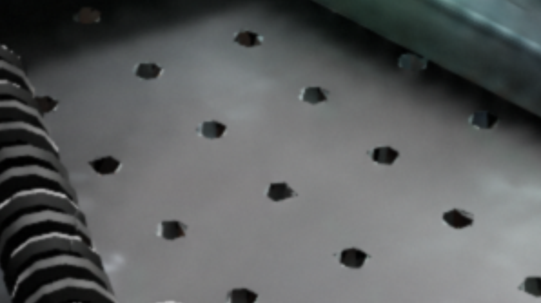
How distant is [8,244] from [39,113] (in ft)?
0.143

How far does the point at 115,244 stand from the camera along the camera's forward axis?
561 millimetres

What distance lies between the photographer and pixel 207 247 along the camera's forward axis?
561 mm

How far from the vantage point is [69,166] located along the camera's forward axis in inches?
22.91

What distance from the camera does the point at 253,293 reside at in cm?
55.0

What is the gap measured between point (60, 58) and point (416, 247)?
97 millimetres

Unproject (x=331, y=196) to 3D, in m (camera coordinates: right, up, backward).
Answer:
(0.012, -0.009, -0.576)

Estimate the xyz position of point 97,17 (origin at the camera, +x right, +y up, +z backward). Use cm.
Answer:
(-3.8, 2.9, -63.1)

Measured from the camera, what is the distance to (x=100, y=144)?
0.589 metres

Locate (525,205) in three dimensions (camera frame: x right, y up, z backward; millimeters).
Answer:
(51, -11, -576)

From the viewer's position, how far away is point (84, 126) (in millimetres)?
594

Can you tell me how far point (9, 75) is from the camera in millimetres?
578

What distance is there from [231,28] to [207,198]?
6.4 centimetres

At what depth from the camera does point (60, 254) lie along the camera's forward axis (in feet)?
1.719

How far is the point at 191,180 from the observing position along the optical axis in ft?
1.901
